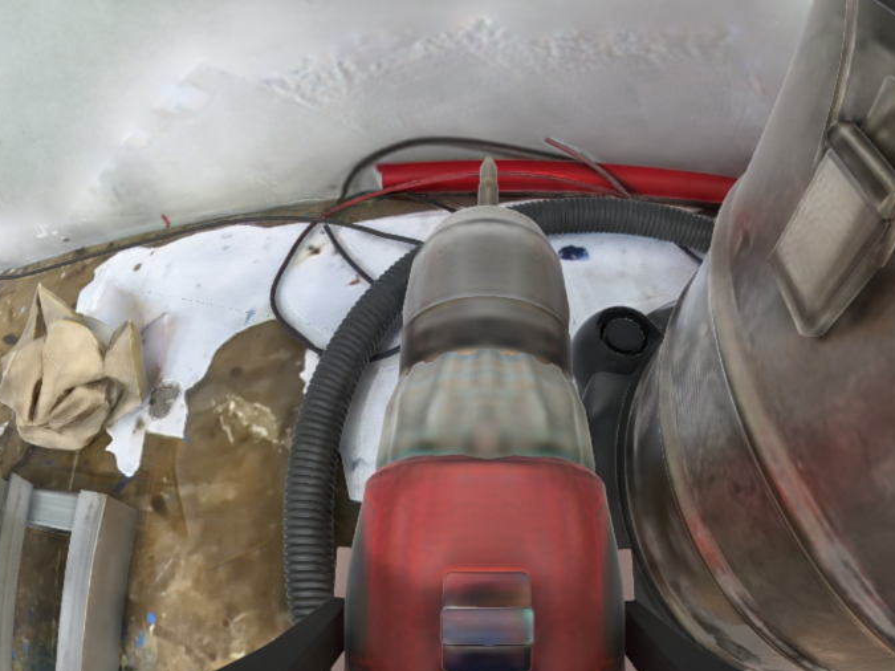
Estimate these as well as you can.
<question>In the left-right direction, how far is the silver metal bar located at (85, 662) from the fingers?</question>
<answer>33.0 cm to the left.</answer>
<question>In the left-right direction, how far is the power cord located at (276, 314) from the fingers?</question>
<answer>21.8 cm to the left.</answer>
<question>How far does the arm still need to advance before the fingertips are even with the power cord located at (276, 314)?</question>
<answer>About 38.2 cm.</answer>
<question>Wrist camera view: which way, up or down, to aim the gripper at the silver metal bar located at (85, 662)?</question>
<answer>Down.</answer>
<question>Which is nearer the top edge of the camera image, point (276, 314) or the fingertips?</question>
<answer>Point (276, 314).</answer>
